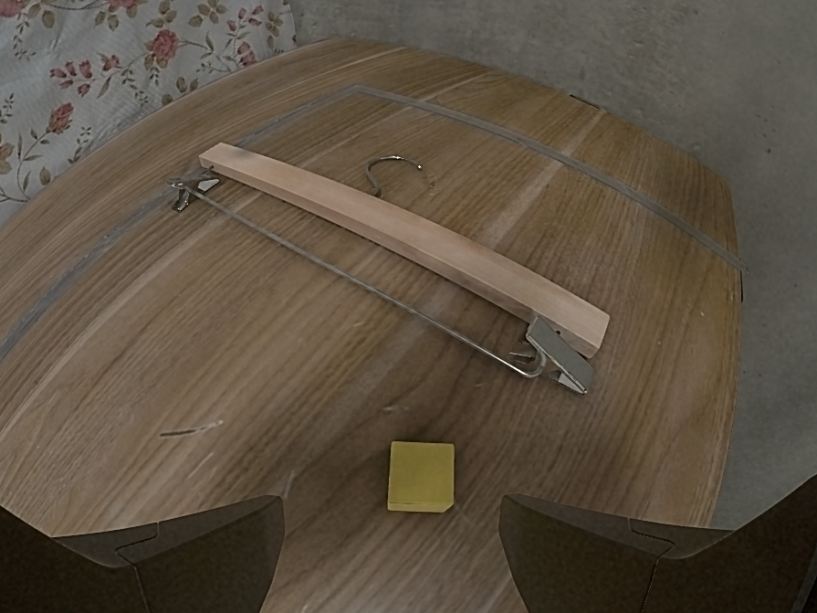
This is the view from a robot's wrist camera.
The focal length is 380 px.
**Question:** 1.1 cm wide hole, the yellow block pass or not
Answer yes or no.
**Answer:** No

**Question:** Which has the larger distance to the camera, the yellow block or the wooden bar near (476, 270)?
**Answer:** wooden bar

